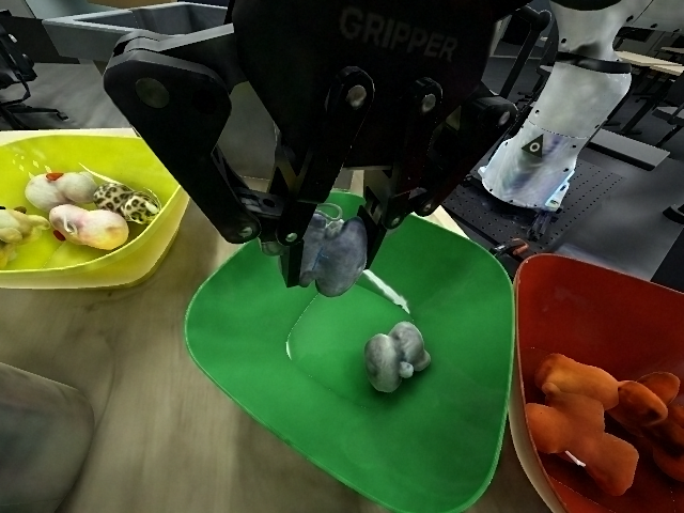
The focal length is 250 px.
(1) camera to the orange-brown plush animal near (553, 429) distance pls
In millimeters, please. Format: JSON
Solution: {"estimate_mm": 174}
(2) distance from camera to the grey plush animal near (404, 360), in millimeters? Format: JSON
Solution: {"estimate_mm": 194}
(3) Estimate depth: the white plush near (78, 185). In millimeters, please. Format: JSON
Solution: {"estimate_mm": 258}
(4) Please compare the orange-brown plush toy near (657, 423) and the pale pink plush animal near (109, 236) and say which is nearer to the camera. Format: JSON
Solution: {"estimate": "orange-brown plush toy"}
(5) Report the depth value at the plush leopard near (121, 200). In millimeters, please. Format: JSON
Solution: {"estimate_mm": 272}
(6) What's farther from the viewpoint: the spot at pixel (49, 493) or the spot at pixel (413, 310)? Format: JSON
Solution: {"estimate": "spot at pixel (413, 310)"}
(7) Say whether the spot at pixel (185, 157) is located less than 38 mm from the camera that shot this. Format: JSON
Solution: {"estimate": false}
